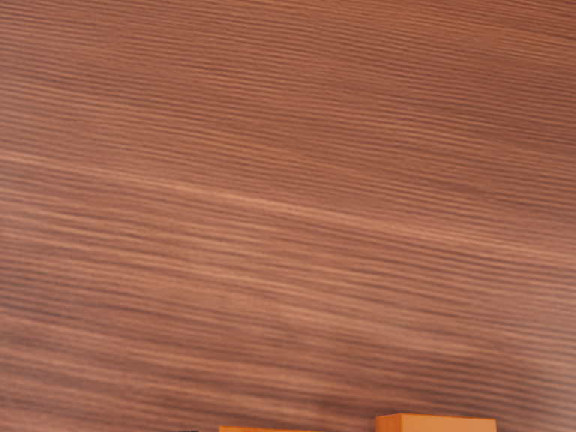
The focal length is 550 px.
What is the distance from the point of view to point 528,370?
160 mm

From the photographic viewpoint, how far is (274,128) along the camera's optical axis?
7.34 inches

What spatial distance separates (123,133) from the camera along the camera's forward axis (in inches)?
7.21

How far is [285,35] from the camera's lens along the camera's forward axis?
20.1 centimetres

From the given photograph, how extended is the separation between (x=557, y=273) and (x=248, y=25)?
0.137 m

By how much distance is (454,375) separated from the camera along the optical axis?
159 mm

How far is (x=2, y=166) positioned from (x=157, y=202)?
0.052 meters

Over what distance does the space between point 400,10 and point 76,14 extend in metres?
0.121

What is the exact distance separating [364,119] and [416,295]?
6.3cm

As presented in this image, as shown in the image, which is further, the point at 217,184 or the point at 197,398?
the point at 217,184

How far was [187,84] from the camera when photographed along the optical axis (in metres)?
0.192

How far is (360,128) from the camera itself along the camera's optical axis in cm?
18.8

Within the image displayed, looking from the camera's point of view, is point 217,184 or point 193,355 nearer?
point 193,355

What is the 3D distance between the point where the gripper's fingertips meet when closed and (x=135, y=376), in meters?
0.079

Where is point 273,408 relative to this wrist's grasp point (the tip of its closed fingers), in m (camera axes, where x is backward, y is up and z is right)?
(-0.064, -0.012, -0.005)

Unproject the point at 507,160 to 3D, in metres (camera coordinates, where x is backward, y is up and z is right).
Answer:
(-0.186, 0.019, 0.075)

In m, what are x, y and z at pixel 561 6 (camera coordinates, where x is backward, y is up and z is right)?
(-0.213, 0.082, 0.107)

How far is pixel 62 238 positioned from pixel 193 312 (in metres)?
0.047

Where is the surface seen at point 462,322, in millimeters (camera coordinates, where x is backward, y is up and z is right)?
(-165, -32, 53)

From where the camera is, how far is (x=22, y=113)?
0.184 meters

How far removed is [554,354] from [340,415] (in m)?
0.067

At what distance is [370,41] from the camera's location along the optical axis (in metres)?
0.202

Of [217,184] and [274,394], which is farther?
[217,184]

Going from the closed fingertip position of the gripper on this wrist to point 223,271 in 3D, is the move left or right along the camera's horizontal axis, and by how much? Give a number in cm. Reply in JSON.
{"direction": "left", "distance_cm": 2.1}
